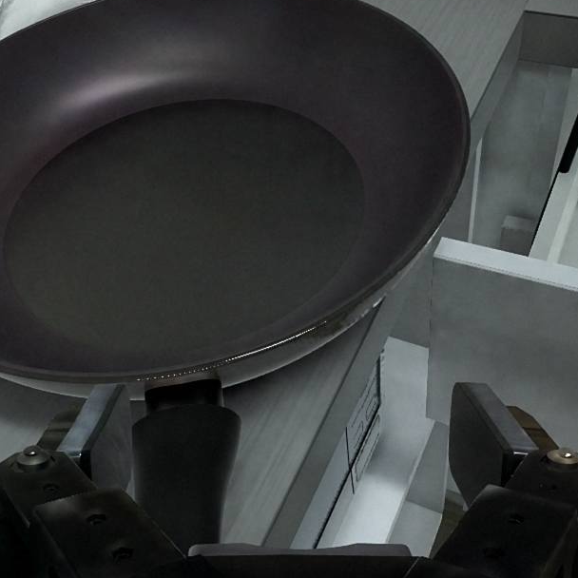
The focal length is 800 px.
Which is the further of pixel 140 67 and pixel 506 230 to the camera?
pixel 506 230

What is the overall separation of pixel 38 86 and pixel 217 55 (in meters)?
0.12

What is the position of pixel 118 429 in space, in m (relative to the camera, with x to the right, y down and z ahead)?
(-0.034, 0.028, 0.158)

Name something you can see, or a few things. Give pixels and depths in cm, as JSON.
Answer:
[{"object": "dark frying pan", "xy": [222, 185], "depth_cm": 45.7}]

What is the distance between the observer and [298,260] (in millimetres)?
413

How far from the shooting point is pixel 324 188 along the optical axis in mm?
447

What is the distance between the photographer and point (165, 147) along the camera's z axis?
1.597 feet

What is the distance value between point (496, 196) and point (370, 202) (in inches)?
13.84

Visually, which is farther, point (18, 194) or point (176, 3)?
point (176, 3)

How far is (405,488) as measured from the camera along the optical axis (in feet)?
2.55

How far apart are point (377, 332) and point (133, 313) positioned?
0.406ft

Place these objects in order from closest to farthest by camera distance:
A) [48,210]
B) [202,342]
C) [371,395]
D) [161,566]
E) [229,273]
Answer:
1. [161,566]
2. [202,342]
3. [229,273]
4. [48,210]
5. [371,395]

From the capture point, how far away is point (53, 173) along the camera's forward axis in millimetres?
481

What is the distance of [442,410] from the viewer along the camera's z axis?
1.937 ft

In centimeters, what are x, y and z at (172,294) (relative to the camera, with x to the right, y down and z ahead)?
(-5.9, 0.3, 40.5)

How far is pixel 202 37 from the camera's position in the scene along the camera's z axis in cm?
52.5

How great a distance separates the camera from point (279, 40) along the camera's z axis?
0.51 meters

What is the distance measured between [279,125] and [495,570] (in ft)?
1.38
